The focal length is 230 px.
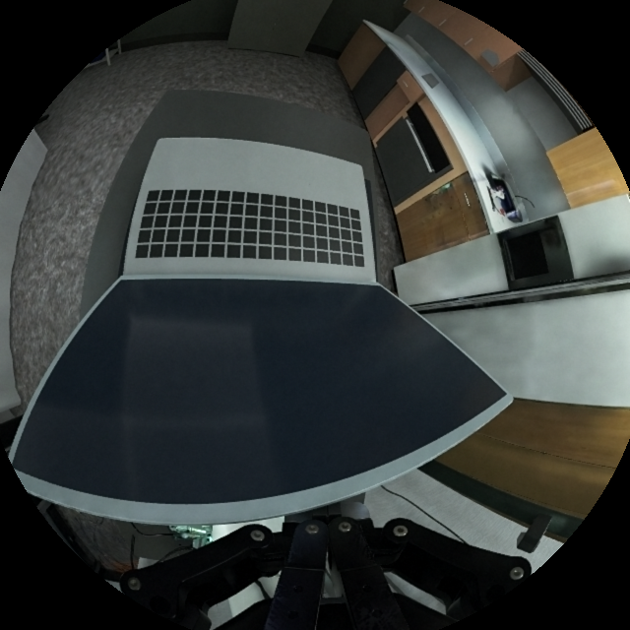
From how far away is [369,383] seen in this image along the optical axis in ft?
0.450

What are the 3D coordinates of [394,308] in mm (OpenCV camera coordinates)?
(89, -7, 251)

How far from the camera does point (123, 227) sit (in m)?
0.303

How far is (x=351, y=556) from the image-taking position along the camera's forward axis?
4.5 cm

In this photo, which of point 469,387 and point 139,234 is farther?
point 139,234

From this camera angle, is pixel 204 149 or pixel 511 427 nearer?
pixel 204 149

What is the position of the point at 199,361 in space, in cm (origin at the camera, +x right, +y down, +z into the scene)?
(-6.8, 2.8, 12.4)

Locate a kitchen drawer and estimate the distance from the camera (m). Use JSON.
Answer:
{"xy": [465, 197], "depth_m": 1.098}

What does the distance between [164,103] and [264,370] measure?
68.5 cm

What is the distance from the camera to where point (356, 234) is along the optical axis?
32.2cm

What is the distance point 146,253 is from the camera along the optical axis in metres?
0.213

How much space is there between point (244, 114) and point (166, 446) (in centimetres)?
64.3

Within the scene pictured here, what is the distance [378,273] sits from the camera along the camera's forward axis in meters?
0.500

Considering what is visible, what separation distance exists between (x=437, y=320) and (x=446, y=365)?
1.327 metres

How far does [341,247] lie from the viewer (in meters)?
0.311

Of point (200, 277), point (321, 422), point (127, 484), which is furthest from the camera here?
point (200, 277)

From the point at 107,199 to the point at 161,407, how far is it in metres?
0.469

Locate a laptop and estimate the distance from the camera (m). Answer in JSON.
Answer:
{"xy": [226, 337], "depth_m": 0.150}

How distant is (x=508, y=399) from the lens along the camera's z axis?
0.452 ft
